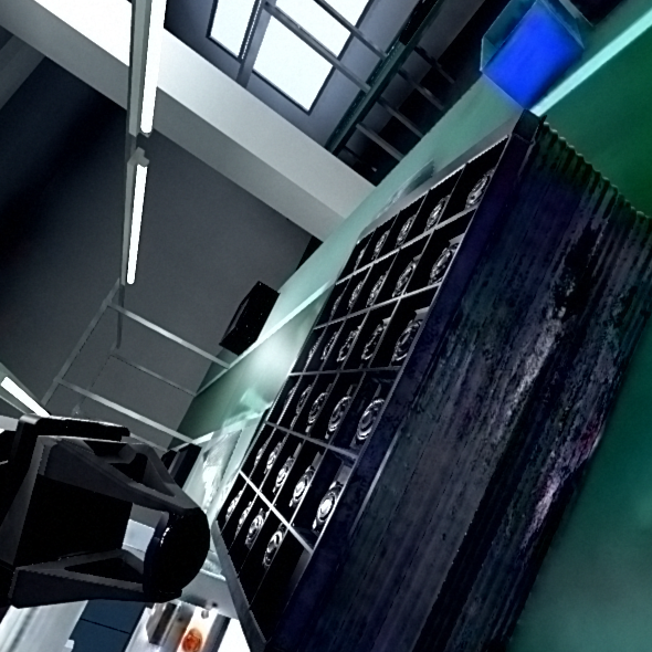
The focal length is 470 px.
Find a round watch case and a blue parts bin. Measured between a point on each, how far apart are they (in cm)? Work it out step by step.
Round watch case: pixel (186, 553), depth ≈ 24.1 cm
Blue parts bin: pixel (545, 48), depth ≈ 80.0 cm
Difference across the image ≈ 79.3 cm
Depth difference = 80.0 − 24.1 = 55.9 cm
Straight-line distance = √(difference across the image² + depth difference²) = √(79.3² + 55.9²) = 97.0 cm
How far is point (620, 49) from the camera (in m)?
0.695
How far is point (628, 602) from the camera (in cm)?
32.7
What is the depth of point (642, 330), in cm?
42.0
